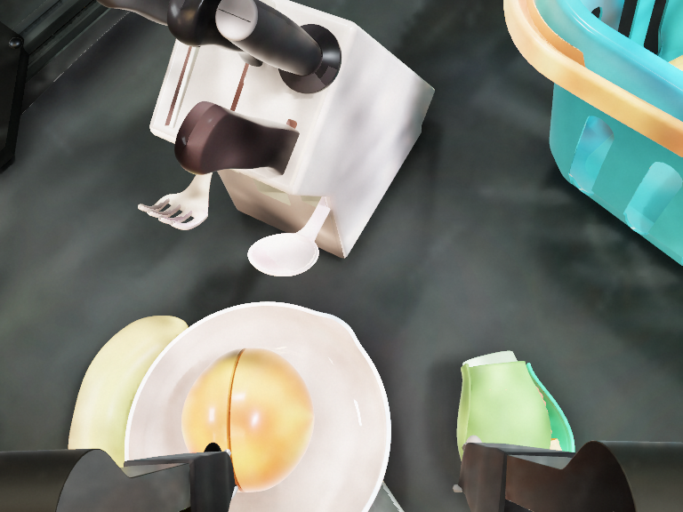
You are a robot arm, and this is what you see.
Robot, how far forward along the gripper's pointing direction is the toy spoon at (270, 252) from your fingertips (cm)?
About 9.1 cm.
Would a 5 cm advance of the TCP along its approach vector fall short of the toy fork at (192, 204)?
Yep.
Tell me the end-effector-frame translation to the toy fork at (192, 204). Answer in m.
Left by 0.065 m, up by 0.079 m, forward by 0.107 m.
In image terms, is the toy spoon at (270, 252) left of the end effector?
Yep.
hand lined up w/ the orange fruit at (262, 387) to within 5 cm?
Yep.
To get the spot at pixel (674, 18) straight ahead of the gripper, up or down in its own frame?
Up.
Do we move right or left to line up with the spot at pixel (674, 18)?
Right.
